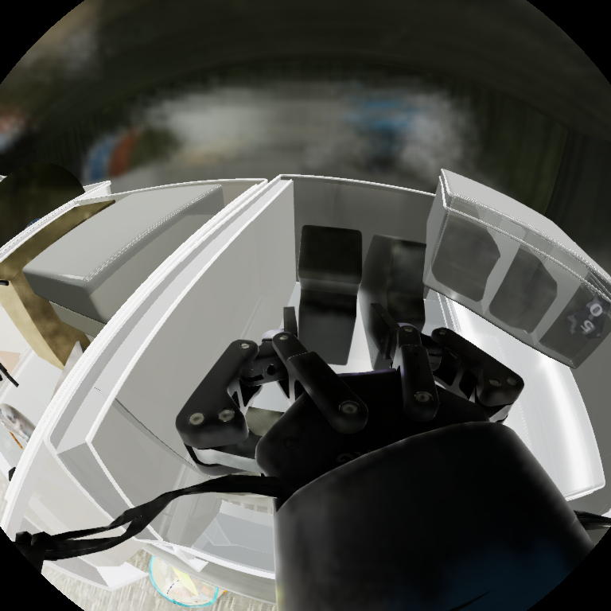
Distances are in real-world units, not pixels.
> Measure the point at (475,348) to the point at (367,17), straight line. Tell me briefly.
~7 in
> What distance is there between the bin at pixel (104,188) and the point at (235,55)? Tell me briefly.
My estimate is 11 in.
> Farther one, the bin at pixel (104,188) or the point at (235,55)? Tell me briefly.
It's the bin at pixel (104,188).
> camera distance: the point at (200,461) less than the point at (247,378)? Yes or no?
yes
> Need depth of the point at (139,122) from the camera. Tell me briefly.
9 in.
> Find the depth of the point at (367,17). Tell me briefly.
About 3 in.
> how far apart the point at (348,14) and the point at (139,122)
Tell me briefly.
roughly 12 in
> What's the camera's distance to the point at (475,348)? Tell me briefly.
4 in or so.
